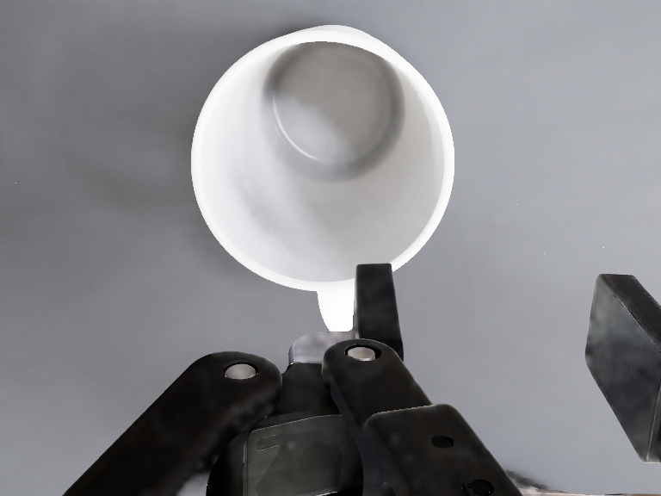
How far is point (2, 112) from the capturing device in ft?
1.22

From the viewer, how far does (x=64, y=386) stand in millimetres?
421

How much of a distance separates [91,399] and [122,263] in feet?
0.27

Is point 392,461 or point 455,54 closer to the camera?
point 392,461

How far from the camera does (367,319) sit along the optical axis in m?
0.14

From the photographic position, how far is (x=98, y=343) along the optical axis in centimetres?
41.1

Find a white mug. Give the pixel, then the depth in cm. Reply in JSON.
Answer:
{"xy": [367, 143], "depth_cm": 36.5}

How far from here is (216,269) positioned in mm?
395

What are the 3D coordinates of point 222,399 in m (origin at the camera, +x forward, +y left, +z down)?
(0.108, 0.015, 0.021)

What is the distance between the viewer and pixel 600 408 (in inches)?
16.41

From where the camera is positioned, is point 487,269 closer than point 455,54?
No

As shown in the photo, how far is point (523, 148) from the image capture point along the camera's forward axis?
0.37m

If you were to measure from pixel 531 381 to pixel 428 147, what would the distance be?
0.18 metres

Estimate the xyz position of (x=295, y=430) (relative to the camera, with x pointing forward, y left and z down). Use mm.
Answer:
(115, 5, 27)

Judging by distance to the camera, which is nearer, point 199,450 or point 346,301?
point 199,450

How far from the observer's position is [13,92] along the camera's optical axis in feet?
1.20

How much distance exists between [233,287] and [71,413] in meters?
0.12

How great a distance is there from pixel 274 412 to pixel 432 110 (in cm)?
14.6
